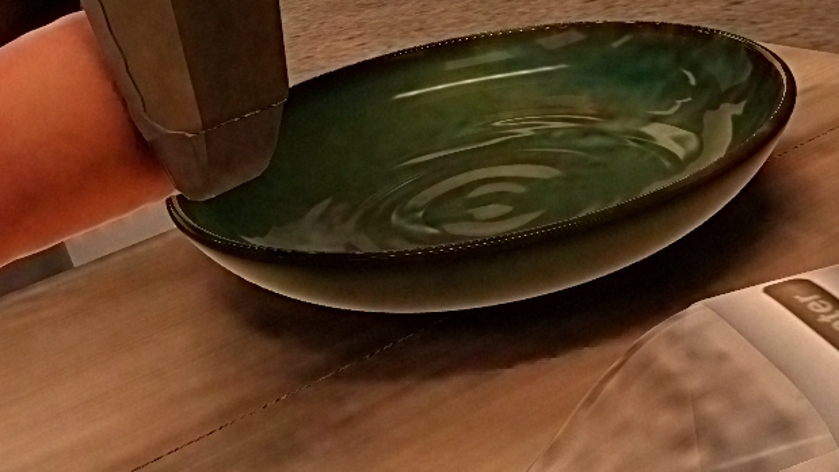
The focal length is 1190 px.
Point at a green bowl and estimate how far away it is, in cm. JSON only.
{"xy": [466, 178], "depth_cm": 42.0}
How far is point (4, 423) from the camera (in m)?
0.334
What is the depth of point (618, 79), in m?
0.446
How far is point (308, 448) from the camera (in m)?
0.295
